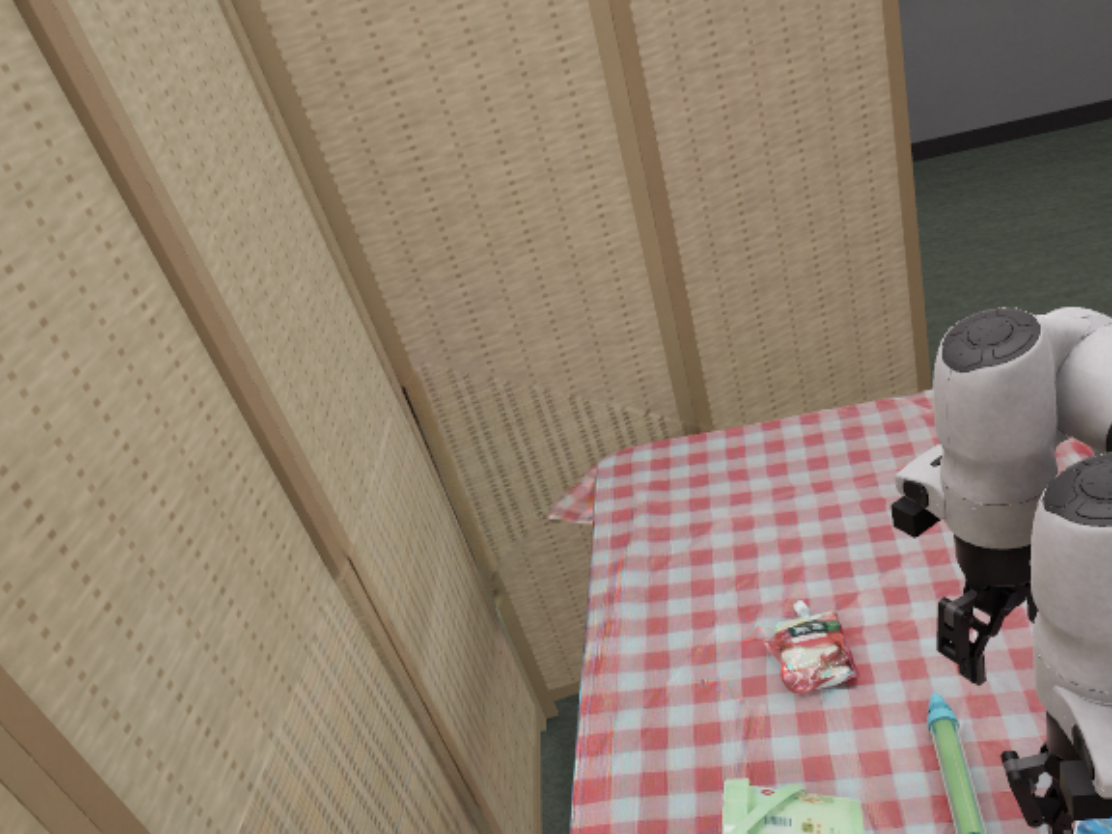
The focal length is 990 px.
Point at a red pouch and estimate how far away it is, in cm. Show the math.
Location: (819, 663)
Edges: (778, 662), (845, 637)
Apparent size = sqrt((845 - 778)^2 + (662 - 637)^2) = 72 px
Real size ≈ 8.6 cm
Distance = focal length * real size / apparent size = 990 * 8.6 / 72 = 118.2 cm
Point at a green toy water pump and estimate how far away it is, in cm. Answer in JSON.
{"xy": [943, 742], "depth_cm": 102.1}
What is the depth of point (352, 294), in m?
1.569
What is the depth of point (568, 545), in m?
1.965
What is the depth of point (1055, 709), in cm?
64.0
